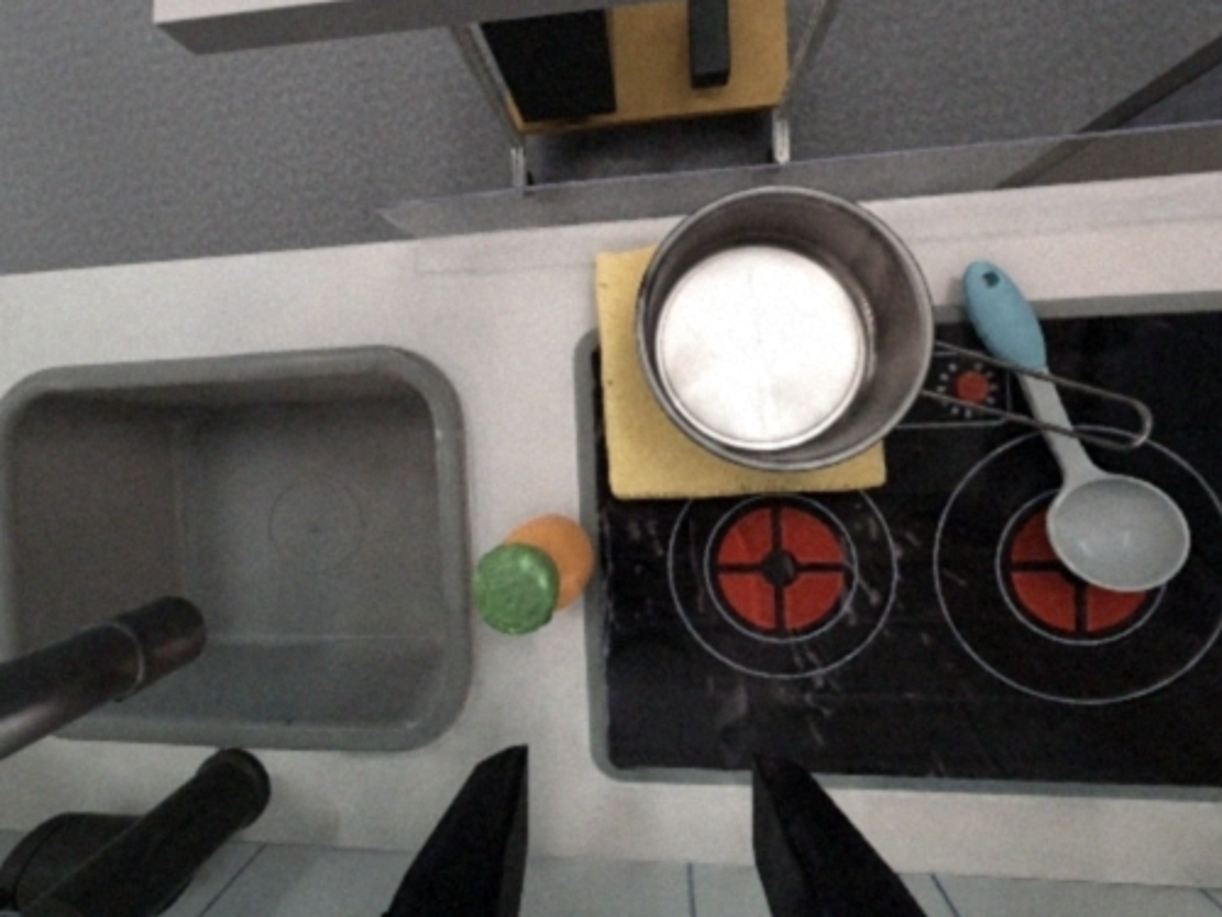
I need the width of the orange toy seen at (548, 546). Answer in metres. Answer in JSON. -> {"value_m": 0.034}
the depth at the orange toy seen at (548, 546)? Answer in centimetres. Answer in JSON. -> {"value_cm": 17.1}
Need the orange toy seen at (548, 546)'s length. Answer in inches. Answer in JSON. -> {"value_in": 2.0}
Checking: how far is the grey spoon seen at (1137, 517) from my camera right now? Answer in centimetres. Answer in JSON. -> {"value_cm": 16.7}
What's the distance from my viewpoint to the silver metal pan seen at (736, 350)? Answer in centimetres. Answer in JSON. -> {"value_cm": 17.6}
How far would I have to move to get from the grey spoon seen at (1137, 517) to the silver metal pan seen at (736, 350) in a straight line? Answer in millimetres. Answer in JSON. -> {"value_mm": 159}
